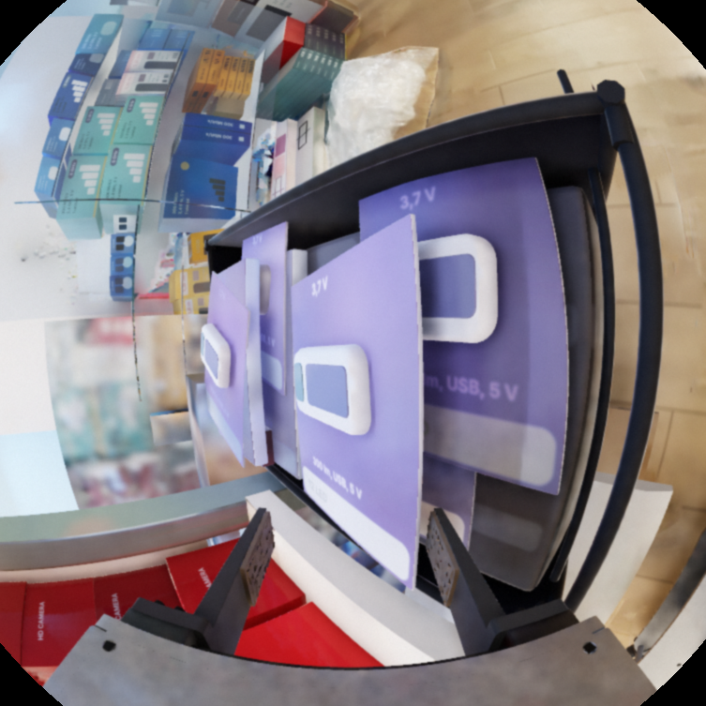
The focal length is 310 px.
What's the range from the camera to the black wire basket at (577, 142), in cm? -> 8.4 centimeters
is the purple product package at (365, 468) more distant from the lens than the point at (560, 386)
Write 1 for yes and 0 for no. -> 1
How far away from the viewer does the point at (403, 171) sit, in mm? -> 149 millimeters
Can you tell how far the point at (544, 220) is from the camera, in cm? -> 11.0 centimeters
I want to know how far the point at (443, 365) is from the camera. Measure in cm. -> 15.9 centimeters
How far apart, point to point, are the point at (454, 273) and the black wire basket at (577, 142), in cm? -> 8.4 centimeters
